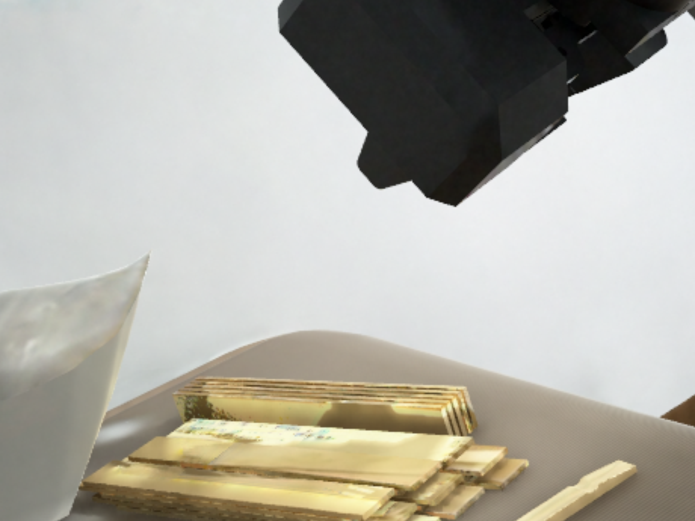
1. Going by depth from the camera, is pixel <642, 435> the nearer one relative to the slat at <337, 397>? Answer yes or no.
Yes.
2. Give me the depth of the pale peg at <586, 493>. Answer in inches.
Looks like 18.9 in.
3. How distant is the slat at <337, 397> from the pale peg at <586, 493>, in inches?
It's about 5.9 in.
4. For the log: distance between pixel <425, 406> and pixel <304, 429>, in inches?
I get 2.6 in.
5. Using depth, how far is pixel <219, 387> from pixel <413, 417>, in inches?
My estimate is 5.0 in.
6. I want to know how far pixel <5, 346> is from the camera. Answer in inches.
I'd say 20.9 in.
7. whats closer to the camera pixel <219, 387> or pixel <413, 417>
Pixel <413, 417> is closer.
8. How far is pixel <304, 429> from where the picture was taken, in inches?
23.6 in or so.
